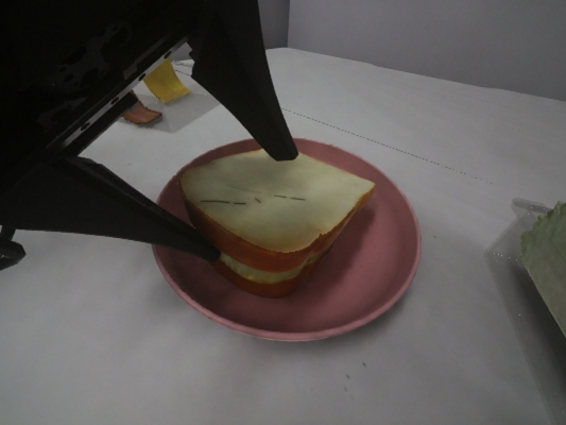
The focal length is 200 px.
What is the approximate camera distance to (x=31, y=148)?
0.068 m

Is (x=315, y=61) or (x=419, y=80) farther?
(x=315, y=61)

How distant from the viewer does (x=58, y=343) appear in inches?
4.63

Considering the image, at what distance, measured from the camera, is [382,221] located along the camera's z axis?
18.7cm

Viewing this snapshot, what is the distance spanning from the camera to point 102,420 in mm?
98

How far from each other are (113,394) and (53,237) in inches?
5.64

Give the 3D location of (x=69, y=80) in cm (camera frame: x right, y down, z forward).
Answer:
(-8.0, -4.9, 7.3)

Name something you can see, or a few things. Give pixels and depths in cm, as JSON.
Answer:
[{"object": "bread slice", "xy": [234, 214], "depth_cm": 10.3}]

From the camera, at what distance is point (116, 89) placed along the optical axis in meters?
0.077

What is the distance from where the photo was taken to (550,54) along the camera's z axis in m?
0.523

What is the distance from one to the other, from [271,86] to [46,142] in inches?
3.55

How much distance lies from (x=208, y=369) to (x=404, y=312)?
0.433 ft

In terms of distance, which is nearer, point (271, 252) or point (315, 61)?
point (271, 252)

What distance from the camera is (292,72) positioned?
599 millimetres

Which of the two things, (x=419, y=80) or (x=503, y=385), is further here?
(x=419, y=80)

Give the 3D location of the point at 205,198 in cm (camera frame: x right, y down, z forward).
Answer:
(-4.2, -0.8, 10.9)

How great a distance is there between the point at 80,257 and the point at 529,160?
56.1 centimetres

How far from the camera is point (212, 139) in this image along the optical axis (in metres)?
0.296
